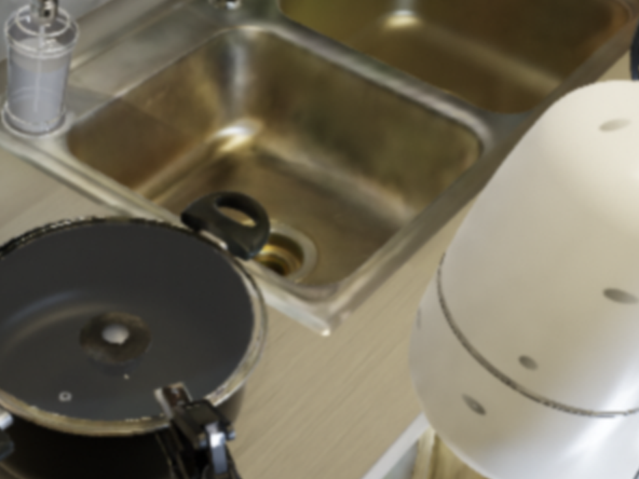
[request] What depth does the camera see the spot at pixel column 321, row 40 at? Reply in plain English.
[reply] The scene depth at the spot at pixel column 321, row 40 is 1.63 m.
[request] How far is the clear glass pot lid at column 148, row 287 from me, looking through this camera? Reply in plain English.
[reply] The scene depth at the clear glass pot lid at column 148, row 287 is 1.13 m.
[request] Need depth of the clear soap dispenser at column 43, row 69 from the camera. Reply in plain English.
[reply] From the viewpoint of this photo, the clear soap dispenser at column 43, row 69 is 1.36 m away.
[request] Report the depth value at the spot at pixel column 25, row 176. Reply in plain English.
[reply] Relative to the camera, the spot at pixel column 25, row 176 sits at a depth of 1.37 m.
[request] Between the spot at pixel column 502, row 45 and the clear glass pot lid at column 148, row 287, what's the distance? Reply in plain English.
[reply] The Euclidean distance from the spot at pixel column 502, row 45 to the clear glass pot lid at column 148, row 287 measures 0.94 m.
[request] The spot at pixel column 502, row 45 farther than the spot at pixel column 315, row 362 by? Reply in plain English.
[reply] Relative to the spot at pixel column 315, row 362, the spot at pixel column 502, row 45 is further back by 0.70 m.
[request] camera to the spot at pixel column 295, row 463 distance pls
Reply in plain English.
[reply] The distance from the camera to the spot at pixel column 295, row 463 is 1.12 m.
